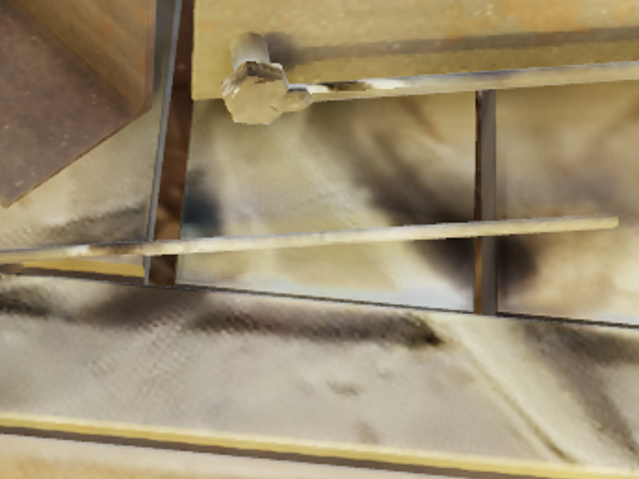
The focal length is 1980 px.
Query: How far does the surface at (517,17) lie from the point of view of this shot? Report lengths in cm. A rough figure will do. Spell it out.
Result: Forty-two centimetres
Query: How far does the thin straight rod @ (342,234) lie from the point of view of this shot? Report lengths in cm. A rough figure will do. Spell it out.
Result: Forty-one centimetres
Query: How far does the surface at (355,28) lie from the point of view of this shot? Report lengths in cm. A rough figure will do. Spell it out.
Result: Forty-two centimetres
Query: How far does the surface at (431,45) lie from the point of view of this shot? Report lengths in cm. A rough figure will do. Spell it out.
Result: Forty-two centimetres
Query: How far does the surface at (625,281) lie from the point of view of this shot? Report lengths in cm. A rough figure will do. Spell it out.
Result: Forty-two centimetres
